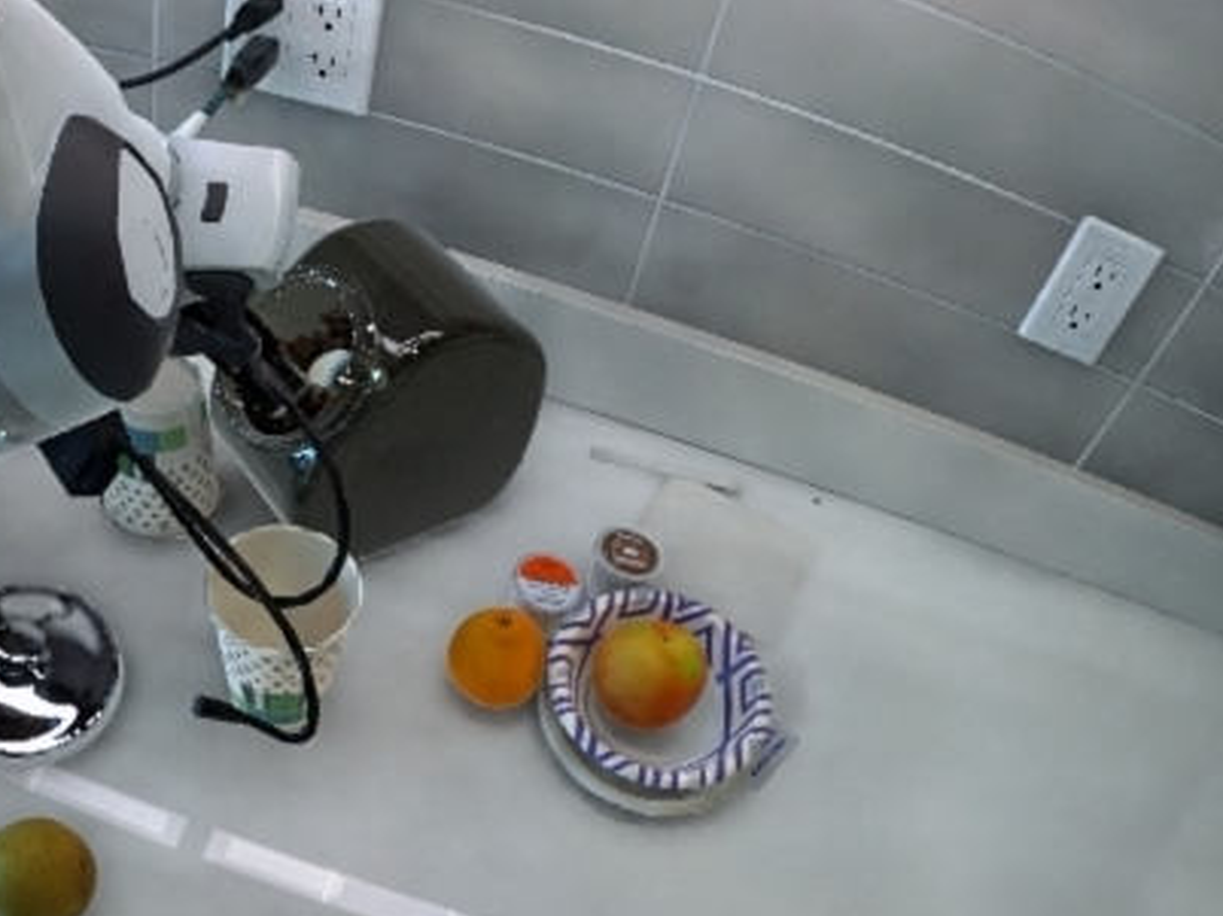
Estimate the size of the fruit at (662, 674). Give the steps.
Physical span ≈ 7.7 cm
Endpoints: (590, 674), (708, 674)
Apparent span = 708 − 590 = 118 px
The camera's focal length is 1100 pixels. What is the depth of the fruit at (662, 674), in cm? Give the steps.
Depth = focal length × physical span / apparent span = 1100 × 7.7 / 118 = 71.8 cm
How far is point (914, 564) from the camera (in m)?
0.862
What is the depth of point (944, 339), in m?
0.781
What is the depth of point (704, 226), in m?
0.774
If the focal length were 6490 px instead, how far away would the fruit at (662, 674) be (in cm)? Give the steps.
Depth = focal length × physical span / apparent span = 6490 × 7.7 / 118 = 423.5 cm
